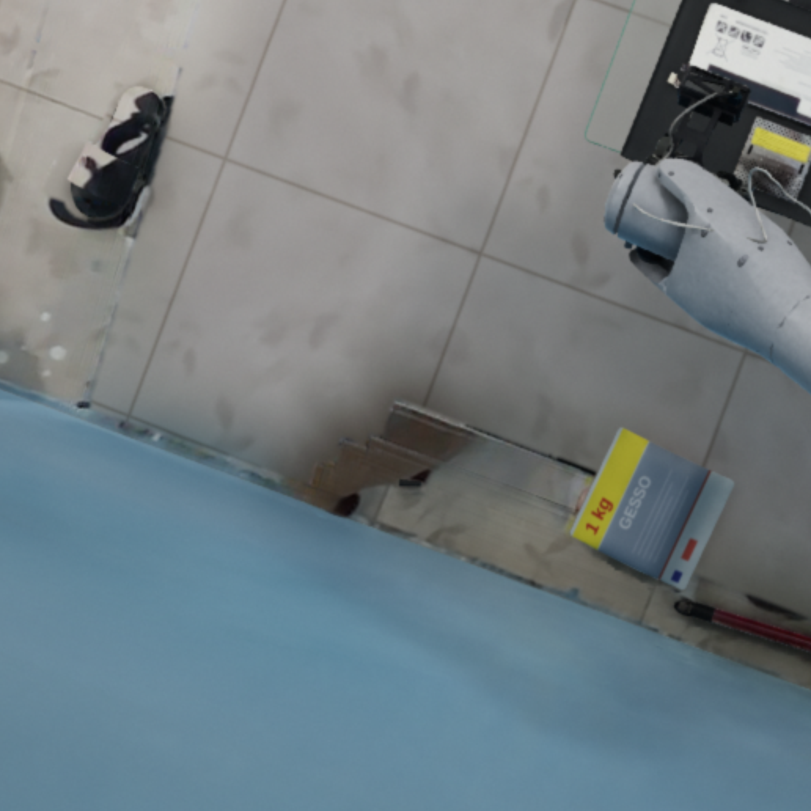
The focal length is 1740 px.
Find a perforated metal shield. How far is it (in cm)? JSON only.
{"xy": [786, 154], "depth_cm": 200.4}
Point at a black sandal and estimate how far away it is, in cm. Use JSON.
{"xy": [95, 192], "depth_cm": 280.7}
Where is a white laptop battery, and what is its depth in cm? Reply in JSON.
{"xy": [747, 54], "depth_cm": 201.2}
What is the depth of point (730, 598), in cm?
273.6
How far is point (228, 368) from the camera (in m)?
2.833
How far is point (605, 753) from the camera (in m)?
1.920
